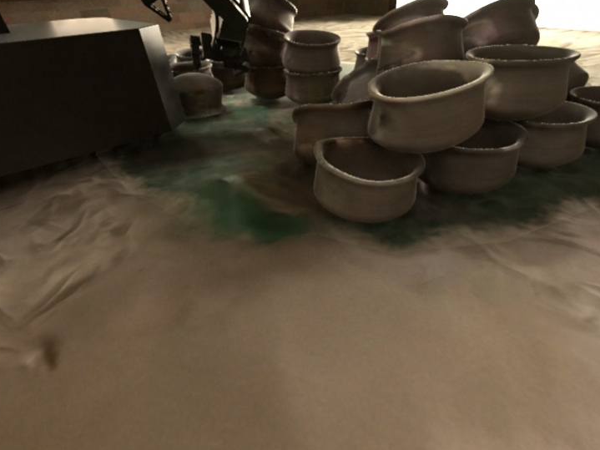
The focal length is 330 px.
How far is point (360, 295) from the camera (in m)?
0.442
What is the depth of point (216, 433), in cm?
31.4
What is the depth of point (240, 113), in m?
1.082
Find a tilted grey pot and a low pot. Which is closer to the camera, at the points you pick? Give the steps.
Tilted grey pot: at (454, 98), depth ≈ 46.0 cm
Low pot: at (374, 169), depth ≈ 65.8 cm
Depths: 46.0 < 65.8
Closer to the camera: tilted grey pot
